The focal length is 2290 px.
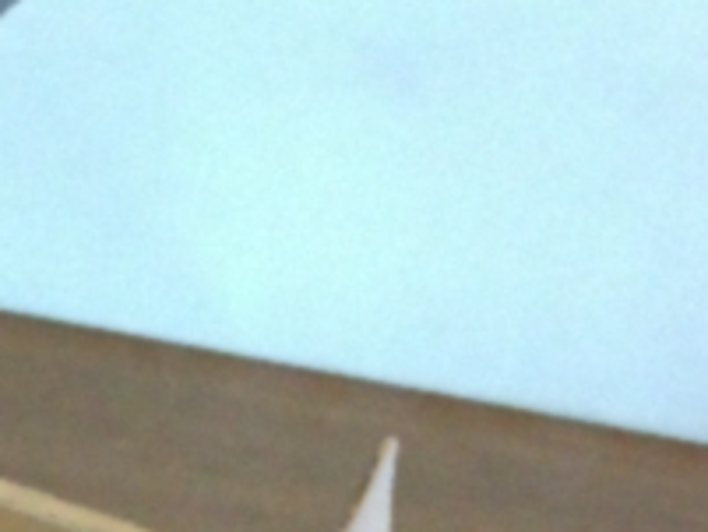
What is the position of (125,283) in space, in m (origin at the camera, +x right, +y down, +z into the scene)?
(-0.071, 0.006, 0.716)

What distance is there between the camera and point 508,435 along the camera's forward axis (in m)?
0.719

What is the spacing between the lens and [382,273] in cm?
72.1

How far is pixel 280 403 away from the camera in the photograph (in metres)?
0.700

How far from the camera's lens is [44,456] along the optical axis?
24.76 inches

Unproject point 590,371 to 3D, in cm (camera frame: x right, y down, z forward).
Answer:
(7.4, 3.3, 73.8)

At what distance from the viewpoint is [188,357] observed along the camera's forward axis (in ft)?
2.348

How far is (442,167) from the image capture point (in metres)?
0.709

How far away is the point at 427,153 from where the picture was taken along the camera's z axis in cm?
70.7

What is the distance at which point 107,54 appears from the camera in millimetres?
688

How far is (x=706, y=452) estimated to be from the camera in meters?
0.744
